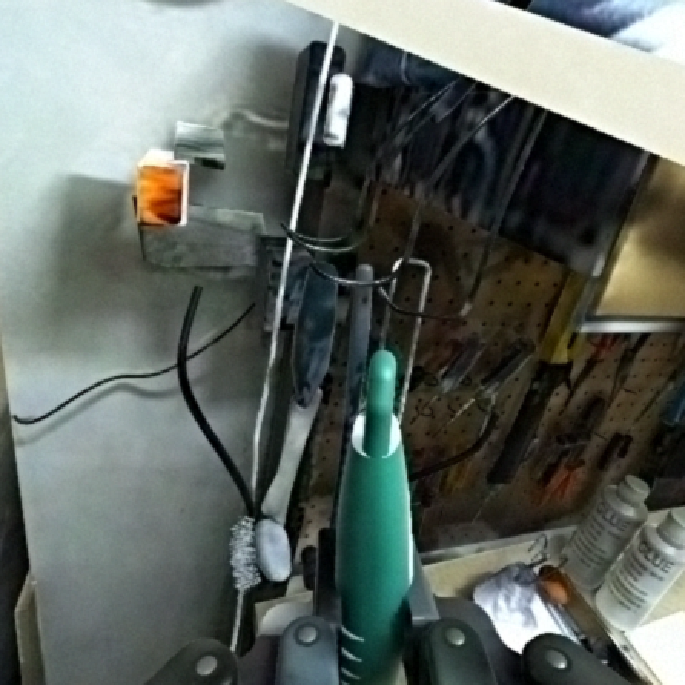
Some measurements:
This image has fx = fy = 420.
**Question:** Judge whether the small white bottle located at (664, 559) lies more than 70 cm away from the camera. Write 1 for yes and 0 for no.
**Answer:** 0

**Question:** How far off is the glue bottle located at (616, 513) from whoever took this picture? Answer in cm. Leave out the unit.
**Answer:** 58.0

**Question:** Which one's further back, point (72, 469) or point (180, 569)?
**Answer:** point (180, 569)

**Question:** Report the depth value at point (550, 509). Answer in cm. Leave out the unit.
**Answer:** 71.9

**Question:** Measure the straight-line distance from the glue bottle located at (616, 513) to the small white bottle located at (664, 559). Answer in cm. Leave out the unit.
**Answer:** 5.8

